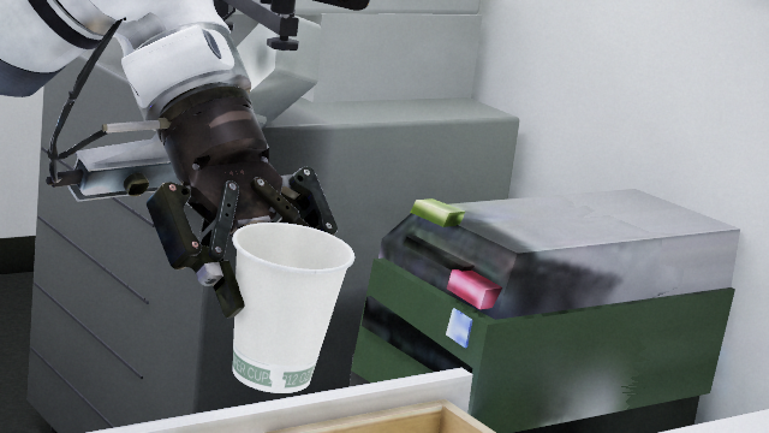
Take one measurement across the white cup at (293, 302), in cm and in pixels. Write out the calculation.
Actual size ≈ 12.5 cm
Edge pixels: (293, 225), (293, 392)
Size in pixels = 392 − 225 = 167 px
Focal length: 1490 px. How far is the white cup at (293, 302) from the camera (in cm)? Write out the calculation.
Distance from the camera = focal length × actual size ÷ size in pixels = 1490 × 12.5 ÷ 167 = 111.5 cm
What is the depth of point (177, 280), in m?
2.472
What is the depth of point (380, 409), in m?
1.460
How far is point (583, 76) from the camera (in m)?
2.574
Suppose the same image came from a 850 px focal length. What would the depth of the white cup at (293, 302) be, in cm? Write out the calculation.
Distance from the camera = focal length × actual size ÷ size in pixels = 850 × 12.5 ÷ 167 = 63.6 cm
